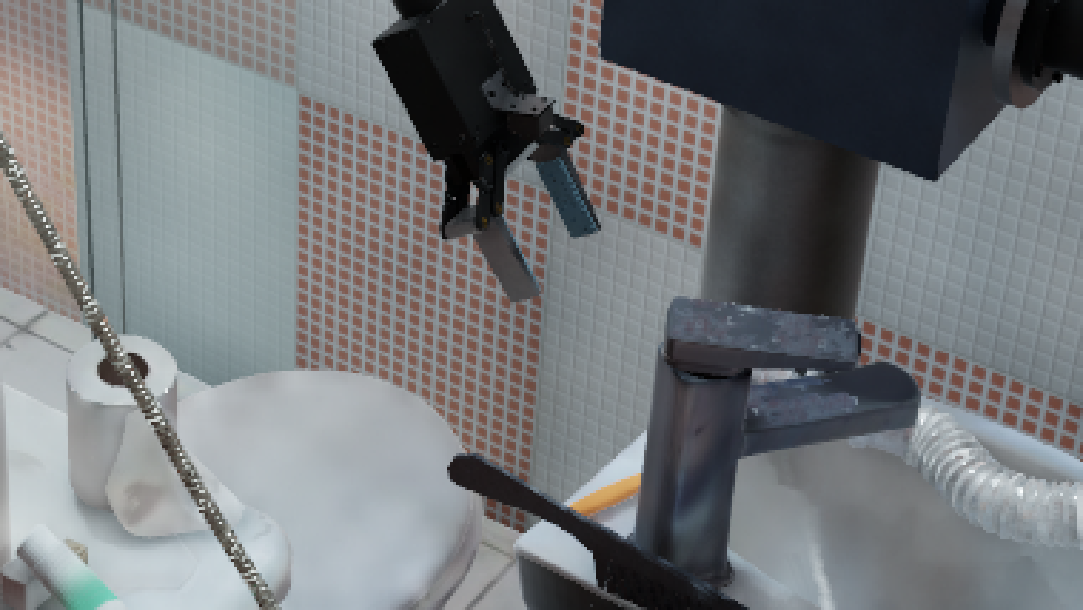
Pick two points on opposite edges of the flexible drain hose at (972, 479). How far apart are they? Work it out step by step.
True span ≈ 4.9 cm
Endpoints: (956, 512), (988, 450)
Span in the image = √((988 − 956)² + (512 − 450)²) = 70 px
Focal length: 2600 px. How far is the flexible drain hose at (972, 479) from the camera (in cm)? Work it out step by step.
Depth = focal length × true span / span in the image = 2600 × 4.9 / 70 = 182.0 cm
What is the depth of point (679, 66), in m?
2.117
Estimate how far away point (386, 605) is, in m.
2.530
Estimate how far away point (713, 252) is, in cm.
222.9
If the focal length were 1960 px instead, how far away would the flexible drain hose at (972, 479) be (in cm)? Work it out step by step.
Depth = focal length × true span / span in the image = 1960 × 4.9 / 70 = 137.2 cm
